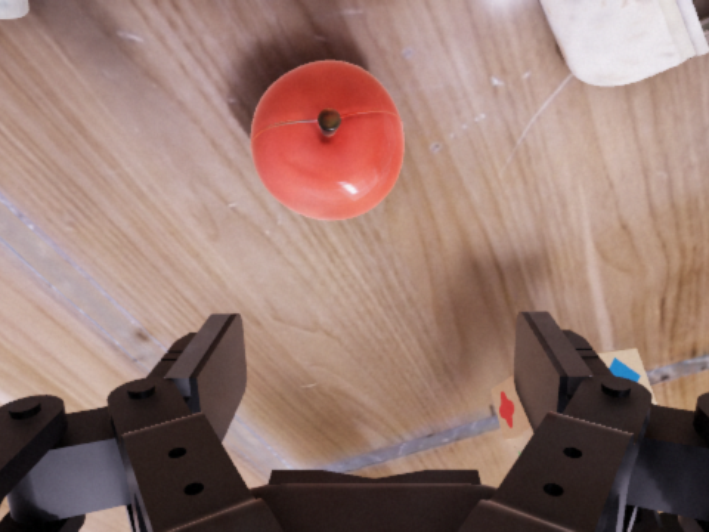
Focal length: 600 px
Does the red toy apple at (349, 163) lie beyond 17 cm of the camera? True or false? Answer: True
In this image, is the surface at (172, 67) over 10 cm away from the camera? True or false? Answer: True
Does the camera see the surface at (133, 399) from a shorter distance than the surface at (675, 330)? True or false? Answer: True
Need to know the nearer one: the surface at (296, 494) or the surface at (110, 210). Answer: I'd say the surface at (296, 494).
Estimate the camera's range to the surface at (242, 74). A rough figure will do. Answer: It's about 24 cm away.
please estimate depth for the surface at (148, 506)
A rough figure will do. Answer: Close to 7 cm.
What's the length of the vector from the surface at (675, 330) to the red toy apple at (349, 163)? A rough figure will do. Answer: Approximately 26 cm.
